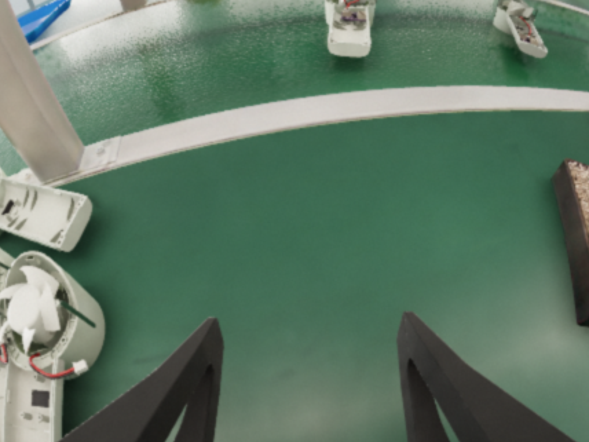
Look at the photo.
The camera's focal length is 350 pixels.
Q1. fingertips to the white handheld fan at (40, 289), forward component along the tool axis only?
A. 1 cm
B. 2 cm
C. 4 cm
A1. C.

Q2. Along the gripper's forward direction, how far do the fingertips have left to the spot at (284, 159)?
A. 17 cm
B. 36 cm
A2. A.

Q3. How far should the hand move laterally to line up with the spot at (36, 216)?
A. left: 21 cm
B. right: 21 cm
A3. A.

Q4. am I lined up on the spot at (284, 159) to within 4 cm
A. Yes
B. No
A4. A.

